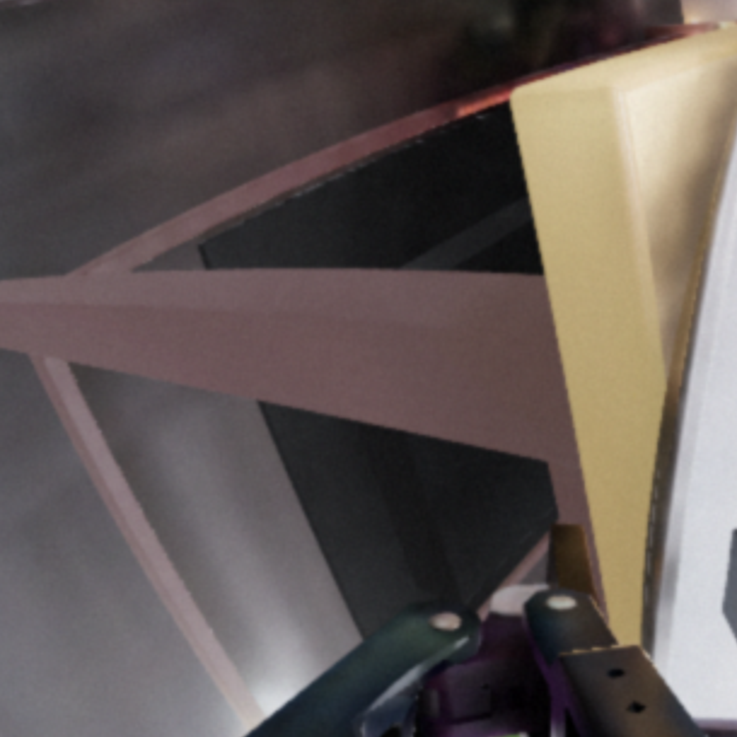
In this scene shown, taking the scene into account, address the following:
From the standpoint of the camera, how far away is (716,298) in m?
0.14

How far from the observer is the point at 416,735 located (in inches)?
4.62

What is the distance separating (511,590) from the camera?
13.4 cm

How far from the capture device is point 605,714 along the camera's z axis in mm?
78

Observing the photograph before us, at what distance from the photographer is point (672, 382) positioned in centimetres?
15.9
